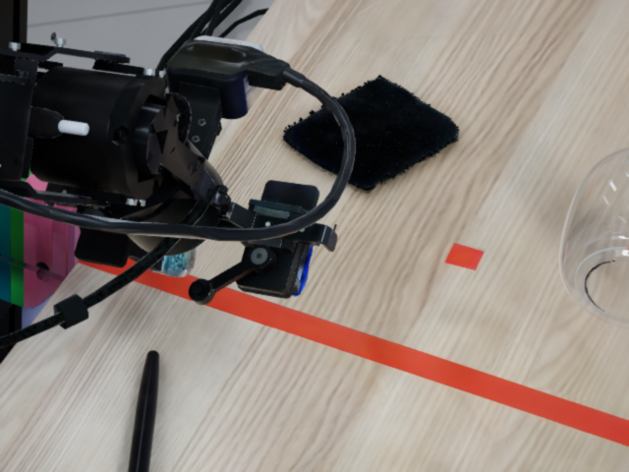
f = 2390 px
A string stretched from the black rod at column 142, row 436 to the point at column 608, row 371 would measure 0.28 m.
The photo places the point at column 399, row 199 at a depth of 1.50 m.
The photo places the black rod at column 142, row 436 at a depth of 1.30 m.
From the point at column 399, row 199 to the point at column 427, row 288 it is 0.08 m.
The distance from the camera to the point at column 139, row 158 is 1.14 m.
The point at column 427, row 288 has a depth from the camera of 1.44 m.
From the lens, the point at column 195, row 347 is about 1.38 m away.
